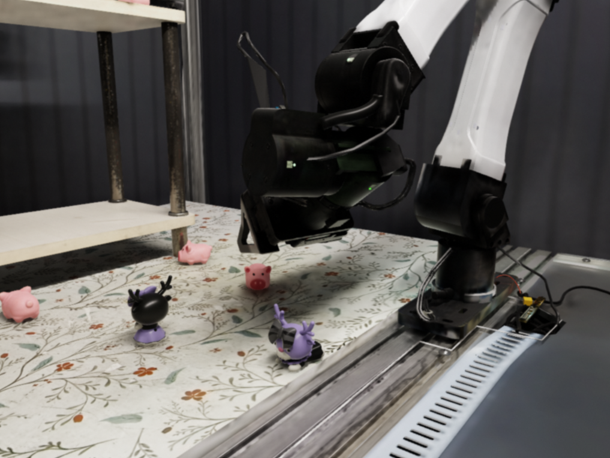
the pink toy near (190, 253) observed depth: 773mm
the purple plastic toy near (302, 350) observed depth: 471mm
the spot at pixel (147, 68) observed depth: 1165mm
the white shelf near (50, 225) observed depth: 729mm
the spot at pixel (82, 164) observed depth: 1087mm
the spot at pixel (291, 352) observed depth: 471mm
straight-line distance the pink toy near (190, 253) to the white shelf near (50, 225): 187mm
